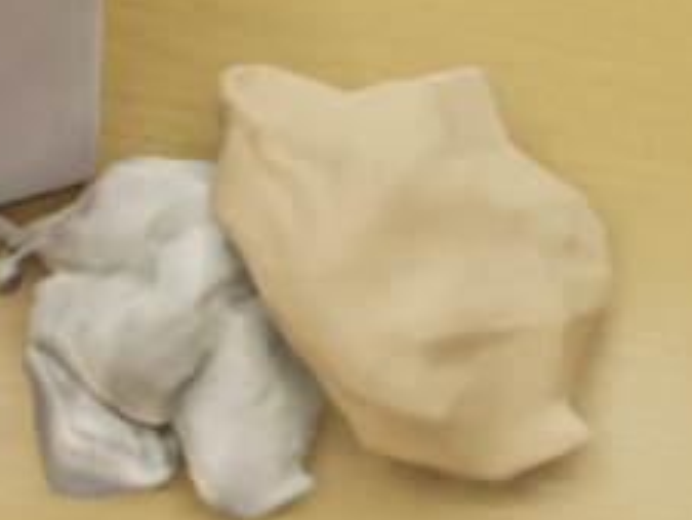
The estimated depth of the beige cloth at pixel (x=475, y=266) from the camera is sixty-eight centimetres.
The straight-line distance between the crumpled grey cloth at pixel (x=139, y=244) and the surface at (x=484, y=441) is seventeen centimetres.
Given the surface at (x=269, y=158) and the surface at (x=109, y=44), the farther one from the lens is the surface at (x=109, y=44).
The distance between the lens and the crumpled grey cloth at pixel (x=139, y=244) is seventy-one centimetres.
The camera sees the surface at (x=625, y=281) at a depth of seventy-five centimetres.
